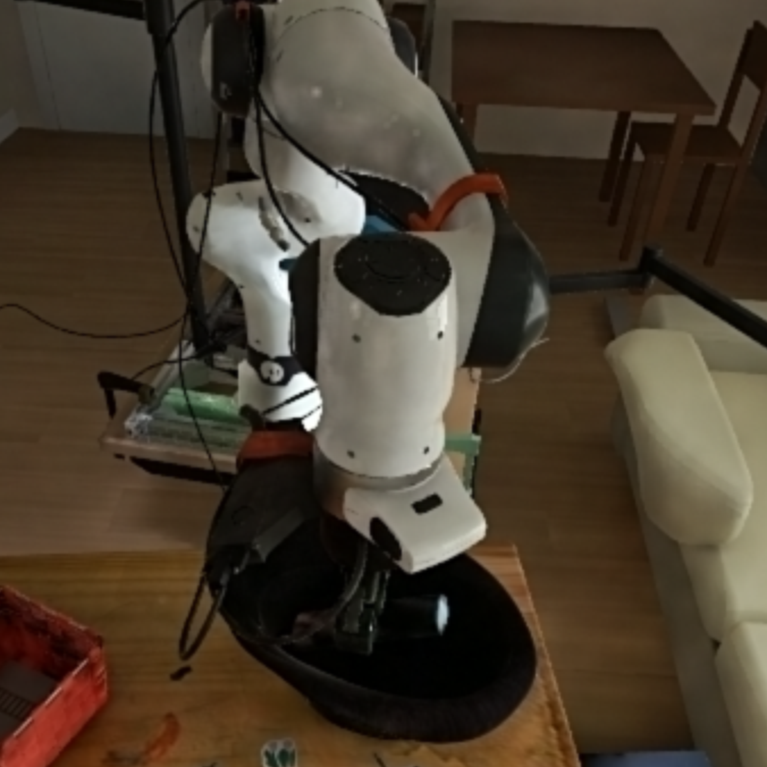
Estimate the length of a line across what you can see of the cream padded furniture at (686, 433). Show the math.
Physical span ≈ 20.8 cm
Opposite edges: (635, 447), (730, 423)
Span in the image = √((730 - 635)² + (447 - 423)²) = 98 px
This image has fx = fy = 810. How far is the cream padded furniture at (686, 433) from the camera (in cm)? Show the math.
Depth = focal length · physical span / span in the image = 810 · 20.8 / 98 = 171.9 cm
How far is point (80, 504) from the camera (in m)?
2.31
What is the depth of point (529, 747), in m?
0.72
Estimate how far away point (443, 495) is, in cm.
53.6
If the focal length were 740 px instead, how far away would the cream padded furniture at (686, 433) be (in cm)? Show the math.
Depth = focal length · physical span / span in the image = 740 · 20.8 / 98 = 157.1 cm
